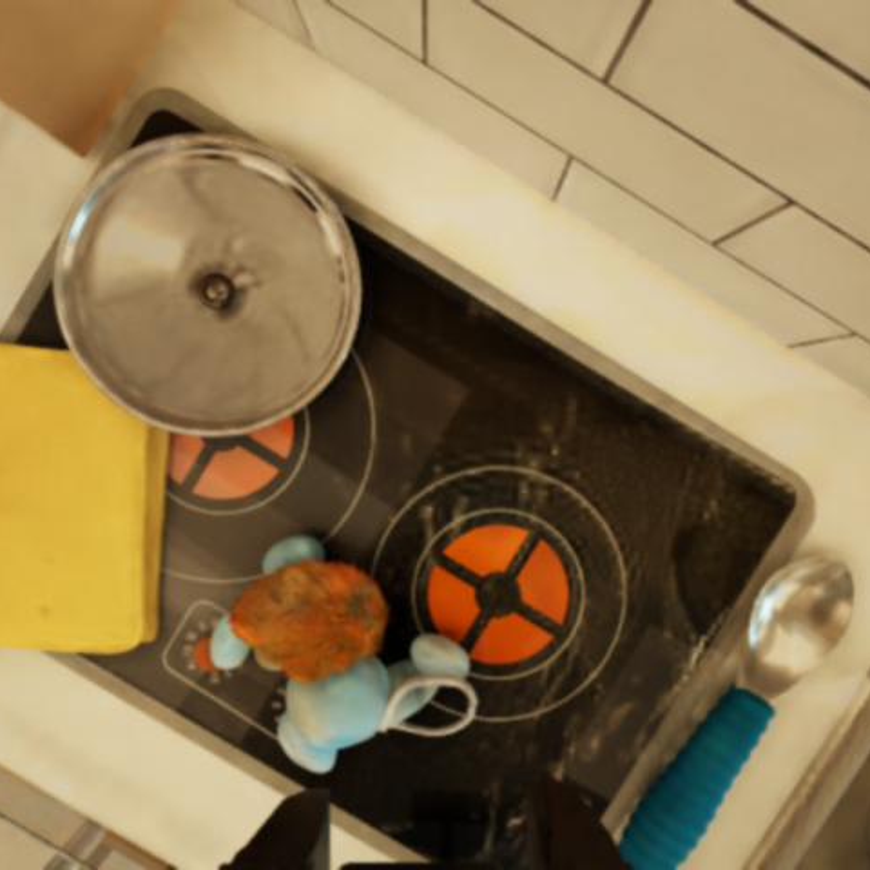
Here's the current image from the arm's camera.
Check whether the silver pot lid at (180,240) measures more than 0.05m from side to side.
yes
How far from the silver pot lid at (180,240) is the plush toy at (328,640)?
0.137m
How far away does the spoon at (675,816) sit from the point where this was shot?
0.199m
